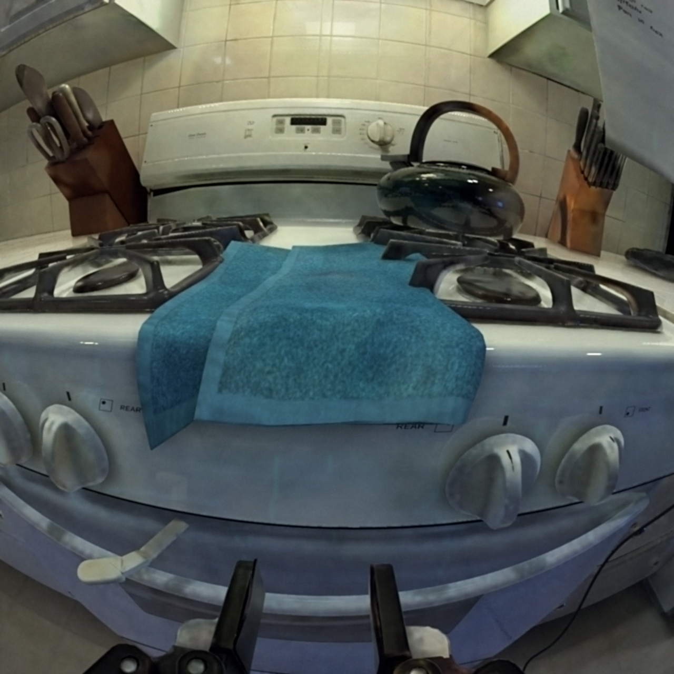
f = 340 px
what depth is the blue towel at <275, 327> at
5.6 inches.
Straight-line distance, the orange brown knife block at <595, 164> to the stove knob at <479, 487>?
23.2 inches.
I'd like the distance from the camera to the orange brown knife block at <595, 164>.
16.5 inches.
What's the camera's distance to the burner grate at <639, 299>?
8.6 inches.
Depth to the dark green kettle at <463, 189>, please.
13.9 inches.
